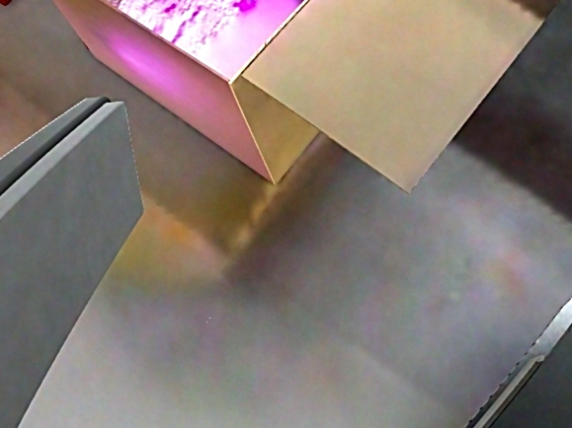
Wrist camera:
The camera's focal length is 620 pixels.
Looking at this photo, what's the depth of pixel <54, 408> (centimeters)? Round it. 99 cm
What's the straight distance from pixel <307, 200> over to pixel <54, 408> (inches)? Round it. 22 in
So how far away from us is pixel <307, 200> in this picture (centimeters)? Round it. 103 cm
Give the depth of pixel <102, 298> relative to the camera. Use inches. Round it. 41 in
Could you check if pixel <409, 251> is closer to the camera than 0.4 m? no
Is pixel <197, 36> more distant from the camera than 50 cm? yes
